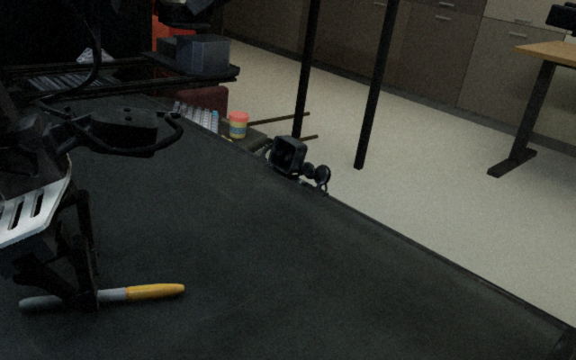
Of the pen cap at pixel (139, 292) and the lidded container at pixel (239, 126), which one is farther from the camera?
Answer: The lidded container
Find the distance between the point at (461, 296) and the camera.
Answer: 51 cm
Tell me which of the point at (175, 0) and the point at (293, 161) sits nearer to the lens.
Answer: The point at (293, 161)
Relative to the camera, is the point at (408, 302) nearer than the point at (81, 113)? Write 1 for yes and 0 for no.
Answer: 1
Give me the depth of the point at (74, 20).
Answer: 104 cm
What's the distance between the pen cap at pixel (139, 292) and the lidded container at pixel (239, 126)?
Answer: 70 cm
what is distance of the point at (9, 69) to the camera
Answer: 95 cm
